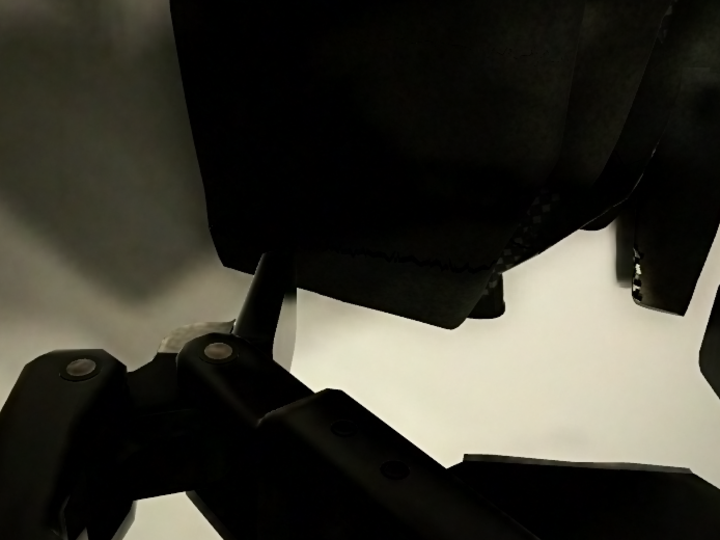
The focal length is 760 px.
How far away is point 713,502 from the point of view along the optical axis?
93mm

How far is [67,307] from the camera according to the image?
28.4cm

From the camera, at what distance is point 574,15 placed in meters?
0.179

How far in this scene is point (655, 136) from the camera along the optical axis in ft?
0.729

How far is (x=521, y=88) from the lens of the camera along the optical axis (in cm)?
18.8

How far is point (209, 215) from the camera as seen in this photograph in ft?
0.771

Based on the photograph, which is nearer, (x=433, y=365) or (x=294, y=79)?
(x=294, y=79)

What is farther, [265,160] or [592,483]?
[265,160]

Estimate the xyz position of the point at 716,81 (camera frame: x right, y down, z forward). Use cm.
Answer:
(10.1, -5.3, 21.5)

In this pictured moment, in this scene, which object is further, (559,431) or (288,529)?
(559,431)

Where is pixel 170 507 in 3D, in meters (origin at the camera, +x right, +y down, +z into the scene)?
(-0.081, 0.102, 0.323)

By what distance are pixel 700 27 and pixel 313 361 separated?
0.171 metres

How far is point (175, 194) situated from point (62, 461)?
0.183 meters

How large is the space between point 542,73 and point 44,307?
0.201m

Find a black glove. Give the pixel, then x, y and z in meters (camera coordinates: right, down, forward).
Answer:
[260,138], at (-0.028, -0.037, 0.216)

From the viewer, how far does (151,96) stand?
9.81 inches

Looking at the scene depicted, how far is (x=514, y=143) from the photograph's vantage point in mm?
197

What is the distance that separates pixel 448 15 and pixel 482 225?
0.058 metres
